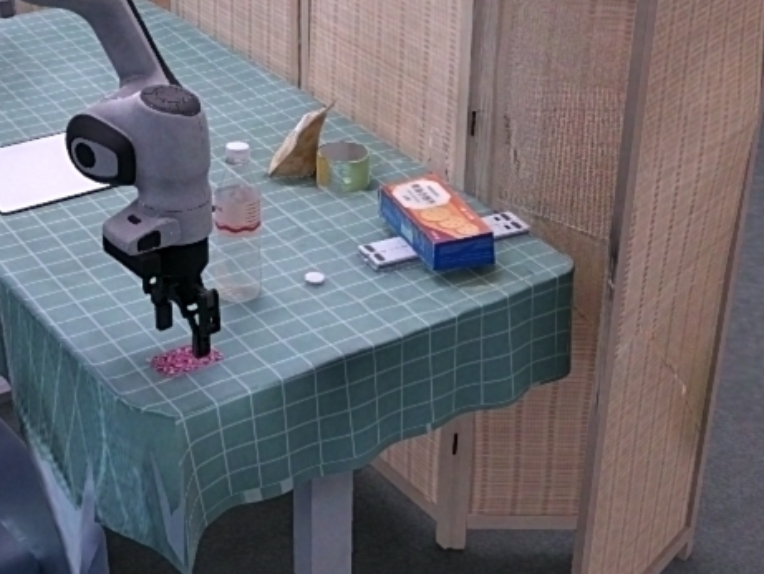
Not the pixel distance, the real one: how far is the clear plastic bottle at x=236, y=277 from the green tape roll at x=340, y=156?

0.45 m.

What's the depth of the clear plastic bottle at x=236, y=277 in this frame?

2.02 m.

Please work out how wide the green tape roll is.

0.08 m.

